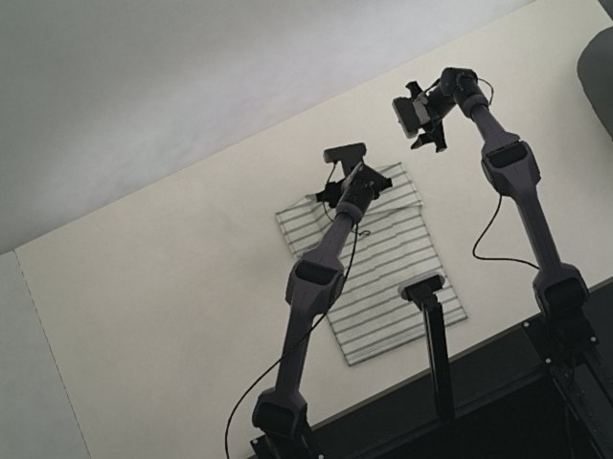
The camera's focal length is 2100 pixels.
In the real scene, point (441,319) and point (295,296) are separated by 0.32 metres, point to point.
Measured from the camera, point (21,293) is 4.51 metres away.
Going straight from point (410,262) to point (408,235) covers 0.07 metres.
Depth-wise, of point (441,319) and point (408,235), the nearer is point (441,319).
Seen from the camera, point (295,296) lies at a depth of 4.04 metres.
